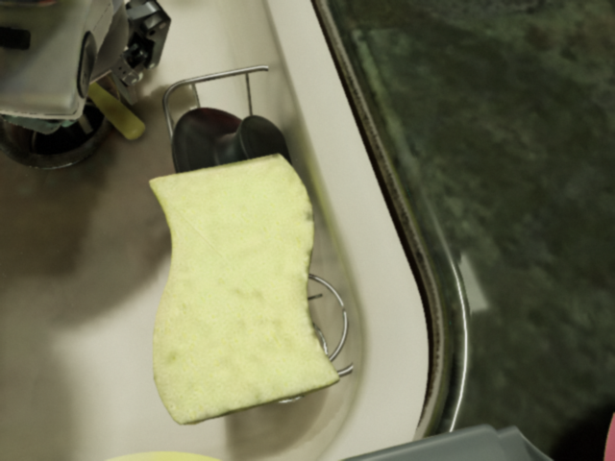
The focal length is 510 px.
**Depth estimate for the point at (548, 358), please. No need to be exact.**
Roughly 17 cm

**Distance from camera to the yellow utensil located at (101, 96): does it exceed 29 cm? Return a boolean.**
True

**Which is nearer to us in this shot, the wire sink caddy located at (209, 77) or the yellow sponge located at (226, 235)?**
The yellow sponge

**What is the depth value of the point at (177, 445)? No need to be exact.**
Roughly 35 cm

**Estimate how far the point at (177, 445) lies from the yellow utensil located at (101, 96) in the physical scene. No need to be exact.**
Roughly 31 cm

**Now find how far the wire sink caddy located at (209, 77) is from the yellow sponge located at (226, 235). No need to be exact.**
Roughly 11 cm

